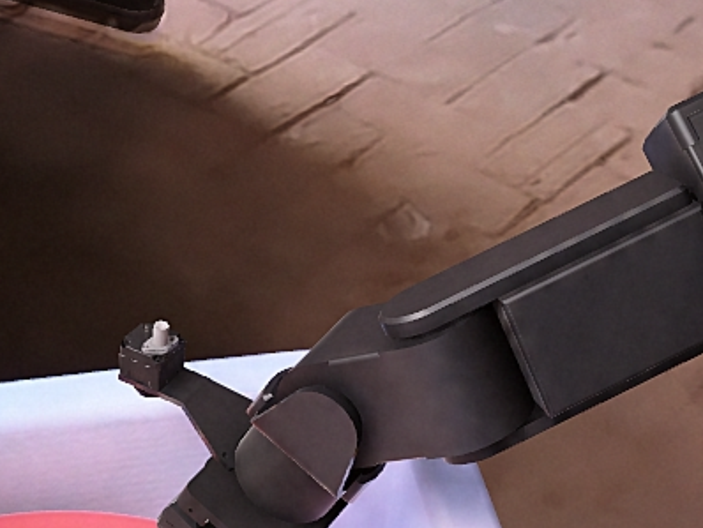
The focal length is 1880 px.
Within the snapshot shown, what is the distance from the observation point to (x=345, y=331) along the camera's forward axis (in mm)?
890

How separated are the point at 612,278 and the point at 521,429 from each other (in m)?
0.08

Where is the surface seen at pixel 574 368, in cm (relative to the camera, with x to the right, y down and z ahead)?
(10.0, 4.7, 84.4)

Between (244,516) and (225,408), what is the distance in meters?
0.06

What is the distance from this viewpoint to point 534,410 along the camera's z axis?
865 mm

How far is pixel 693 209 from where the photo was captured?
838 millimetres

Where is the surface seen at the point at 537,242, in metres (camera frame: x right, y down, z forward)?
(0.085, -0.010, 0.853)

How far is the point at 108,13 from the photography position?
2.69 m

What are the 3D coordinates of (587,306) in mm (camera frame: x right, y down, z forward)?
(105, 19, 838)

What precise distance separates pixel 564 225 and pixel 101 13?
192.1 centimetres

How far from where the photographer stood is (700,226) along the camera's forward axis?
0.84 m

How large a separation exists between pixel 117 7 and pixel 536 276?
194.0 cm

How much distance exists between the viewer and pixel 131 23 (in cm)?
269.3

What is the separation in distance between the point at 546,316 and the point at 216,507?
199 millimetres

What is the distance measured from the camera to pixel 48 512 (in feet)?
3.39

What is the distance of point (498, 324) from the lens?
0.85 meters

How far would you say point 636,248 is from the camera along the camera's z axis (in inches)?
32.90
